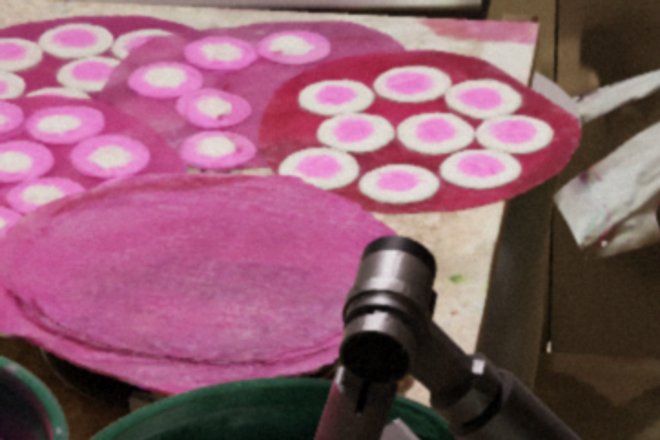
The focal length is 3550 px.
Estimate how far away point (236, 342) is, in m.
3.283
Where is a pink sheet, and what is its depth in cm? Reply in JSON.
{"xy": [150, 272], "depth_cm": 339.2}
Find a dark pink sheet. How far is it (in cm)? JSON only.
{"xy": [400, 150], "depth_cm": 376.5}
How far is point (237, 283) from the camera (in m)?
3.376
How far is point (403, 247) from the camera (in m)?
2.445
